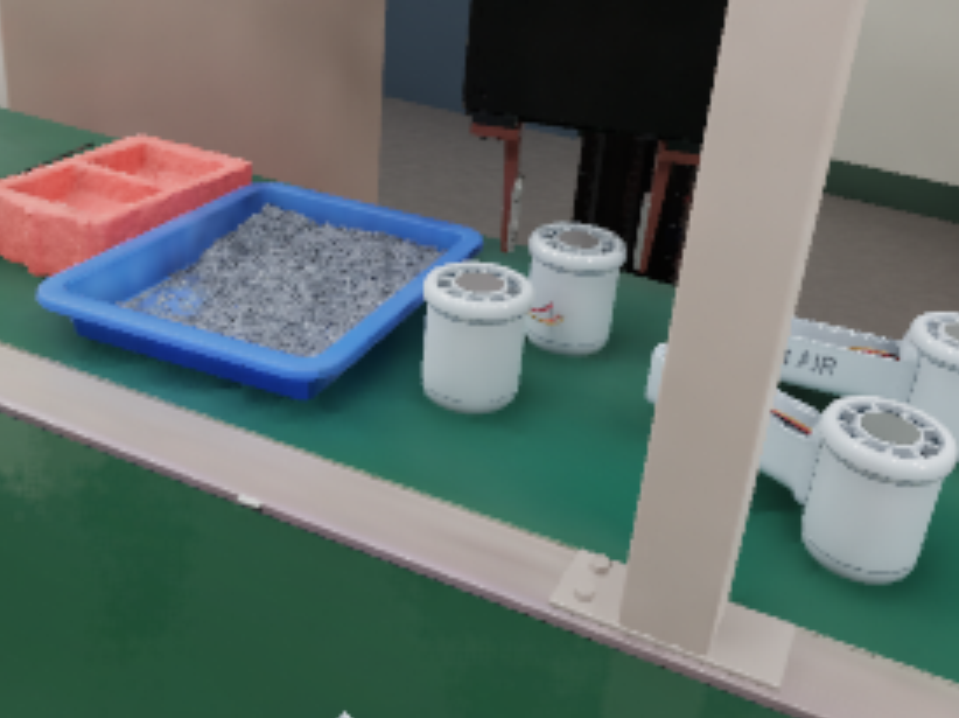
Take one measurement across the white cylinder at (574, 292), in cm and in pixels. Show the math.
Real size ≈ 7.7 cm
Opposite edges: (572, 356), (578, 224)
Size in the image = √((578 - 572)² + (356 - 224)²) = 132 px
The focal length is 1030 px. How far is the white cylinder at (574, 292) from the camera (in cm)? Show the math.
Distance = focal length × real size / size in the image = 1030 × 7.7 / 132 = 60.1 cm
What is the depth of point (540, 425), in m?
0.524
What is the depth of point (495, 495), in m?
0.465
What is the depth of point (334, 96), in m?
1.370
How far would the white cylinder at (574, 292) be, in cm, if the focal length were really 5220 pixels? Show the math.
Distance = focal length × real size / size in the image = 5220 × 7.7 / 132 = 304.5 cm
